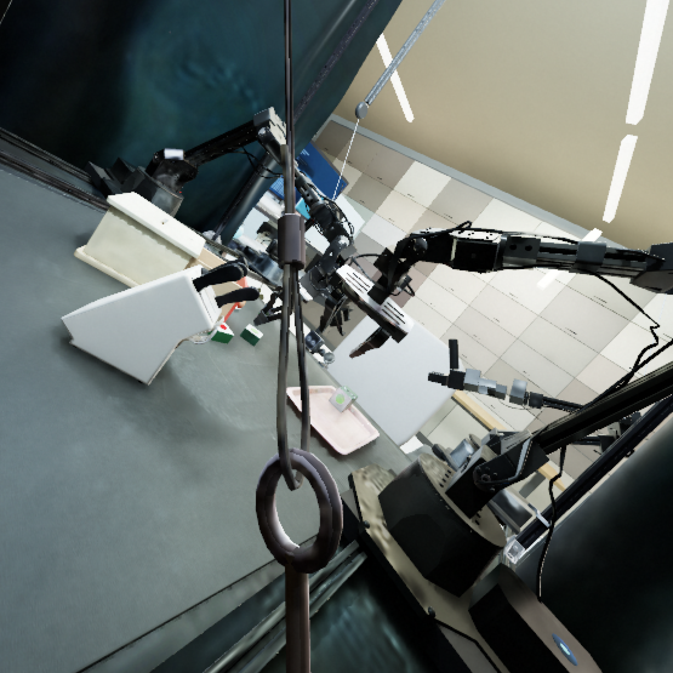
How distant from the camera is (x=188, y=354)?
49.3 cm

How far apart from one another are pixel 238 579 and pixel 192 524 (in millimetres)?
56

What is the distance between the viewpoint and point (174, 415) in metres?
0.37

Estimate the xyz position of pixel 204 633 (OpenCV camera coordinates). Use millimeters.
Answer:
(-88, 194, 232)

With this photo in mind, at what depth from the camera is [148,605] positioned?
0.22 m

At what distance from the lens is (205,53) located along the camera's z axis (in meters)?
0.87

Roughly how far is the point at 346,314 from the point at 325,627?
885 mm

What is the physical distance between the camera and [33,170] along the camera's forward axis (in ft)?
2.04

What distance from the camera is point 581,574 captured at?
471 mm

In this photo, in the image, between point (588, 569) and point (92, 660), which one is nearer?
point (92, 660)

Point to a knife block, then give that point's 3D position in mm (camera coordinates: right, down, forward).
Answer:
(150, 314), at (-196, -24, 346)

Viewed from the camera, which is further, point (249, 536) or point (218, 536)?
point (249, 536)

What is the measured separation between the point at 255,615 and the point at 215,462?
138 mm

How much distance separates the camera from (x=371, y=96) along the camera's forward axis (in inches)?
42.63

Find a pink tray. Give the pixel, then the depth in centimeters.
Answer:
[353, 425], 70.0 centimeters

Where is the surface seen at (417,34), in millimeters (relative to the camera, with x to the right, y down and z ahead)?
(256, -972, 1046)

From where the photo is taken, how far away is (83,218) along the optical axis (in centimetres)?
62.8

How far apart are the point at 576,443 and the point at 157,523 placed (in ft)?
2.87

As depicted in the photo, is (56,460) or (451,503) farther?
(451,503)
